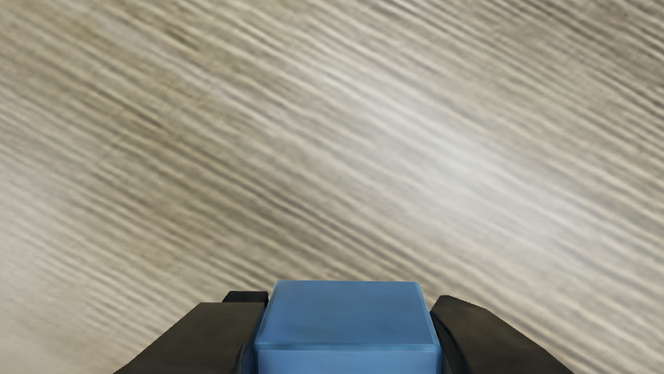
Query: Work out which of the point at (303, 87) and the point at (438, 353) is closer to the camera.
Result: the point at (438, 353)
Query: Are the camera and the point at (59, 223) separated by more than 0.3 m?
Result: no
Query: Estimate how far from the lens the point at (598, 103) is. Roughly is fine.
Result: about 0.17 m
Query: How far is the point at (59, 223) from the point at (303, 87)? Roughly is fine.
Result: about 0.09 m
Query: In terms of distance from the camera, does the point at (427, 22) exceed the point at (416, 291)?
Result: yes
Query: At what distance from the camera does the point at (28, 76) appear? Roughly is fine.
Result: about 0.17 m
